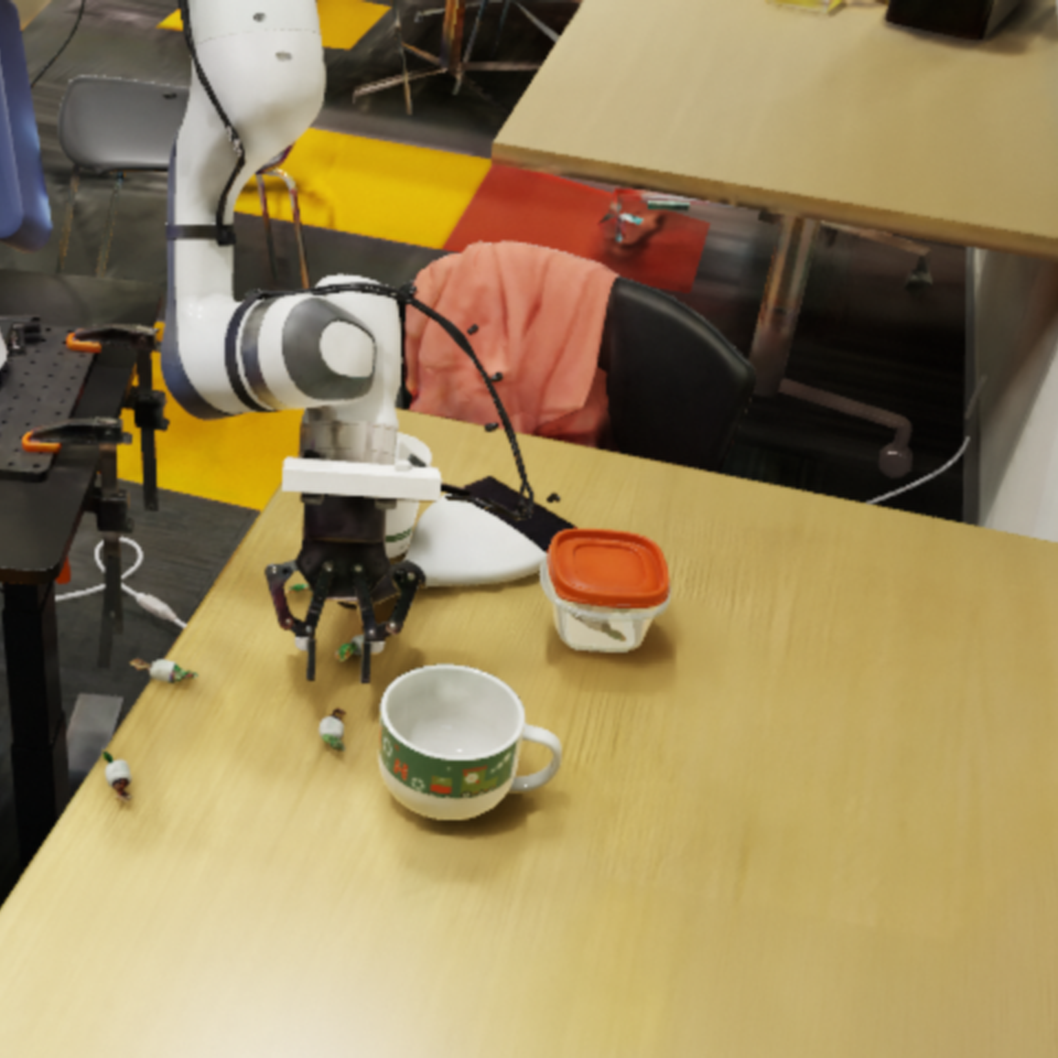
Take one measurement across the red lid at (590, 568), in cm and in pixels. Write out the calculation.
True span ≈ 11.5 cm
Edge pixels: (548, 568), (667, 568)
Span in pixels = 667 - 548 = 119 px
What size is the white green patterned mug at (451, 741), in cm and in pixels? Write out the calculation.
True span ≈ 15.0 cm
Edge pixels: (379, 741), (559, 741)
Span in pixels = 559 - 379 = 180 px
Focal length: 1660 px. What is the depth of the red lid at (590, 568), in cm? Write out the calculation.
Depth = focal length · true span / span in pixels = 1660 · 11.5 / 119 = 160.4 cm
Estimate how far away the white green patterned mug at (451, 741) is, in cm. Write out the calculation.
Depth = focal length · true span / span in pixels = 1660 · 15.0 / 180 = 138.3 cm
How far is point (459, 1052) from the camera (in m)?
1.208
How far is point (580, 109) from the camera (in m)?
2.795
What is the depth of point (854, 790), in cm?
146.3
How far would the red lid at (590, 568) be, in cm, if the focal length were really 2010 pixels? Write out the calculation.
Depth = focal length · true span / span in pixels = 2010 · 11.5 / 119 = 194.2 cm
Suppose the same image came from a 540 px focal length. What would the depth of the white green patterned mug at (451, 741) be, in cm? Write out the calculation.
Depth = focal length · true span / span in pixels = 540 · 15.0 / 180 = 45.0 cm
